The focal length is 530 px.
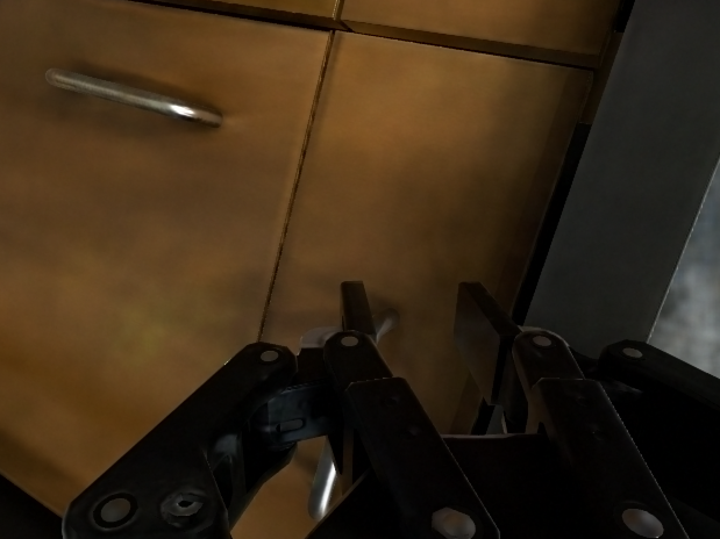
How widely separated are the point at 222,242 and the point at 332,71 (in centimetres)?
10.6

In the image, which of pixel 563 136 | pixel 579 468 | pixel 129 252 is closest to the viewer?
pixel 579 468

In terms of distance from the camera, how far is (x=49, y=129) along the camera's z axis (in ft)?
1.07

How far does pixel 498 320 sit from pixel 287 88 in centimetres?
17.3

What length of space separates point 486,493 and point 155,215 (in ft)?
0.87

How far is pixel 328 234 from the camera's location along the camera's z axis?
0.26 meters

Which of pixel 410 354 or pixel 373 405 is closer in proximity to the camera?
pixel 373 405

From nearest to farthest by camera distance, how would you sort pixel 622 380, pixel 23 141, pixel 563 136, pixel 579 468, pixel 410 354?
pixel 579 468
pixel 622 380
pixel 563 136
pixel 410 354
pixel 23 141

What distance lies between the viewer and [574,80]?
8.44 inches

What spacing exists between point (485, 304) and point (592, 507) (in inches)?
3.12

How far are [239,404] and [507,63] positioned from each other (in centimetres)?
18.6

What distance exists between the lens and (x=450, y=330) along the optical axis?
242 millimetres

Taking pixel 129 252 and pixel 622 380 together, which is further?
pixel 129 252

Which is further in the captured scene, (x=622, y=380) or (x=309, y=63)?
(x=309, y=63)

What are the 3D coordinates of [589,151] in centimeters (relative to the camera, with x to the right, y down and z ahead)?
(7.8, -4.1, 18.5)

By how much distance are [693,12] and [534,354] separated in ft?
0.42

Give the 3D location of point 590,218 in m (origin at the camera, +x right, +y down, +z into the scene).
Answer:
(0.079, -0.018, 0.187)

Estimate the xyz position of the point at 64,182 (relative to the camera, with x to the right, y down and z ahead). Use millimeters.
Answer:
(-189, -55, 325)

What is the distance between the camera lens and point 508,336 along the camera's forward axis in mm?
135

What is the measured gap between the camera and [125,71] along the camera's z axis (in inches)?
11.75

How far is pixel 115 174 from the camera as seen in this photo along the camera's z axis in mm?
308

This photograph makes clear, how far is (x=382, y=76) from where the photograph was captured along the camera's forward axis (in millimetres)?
243

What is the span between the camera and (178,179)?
0.29 meters
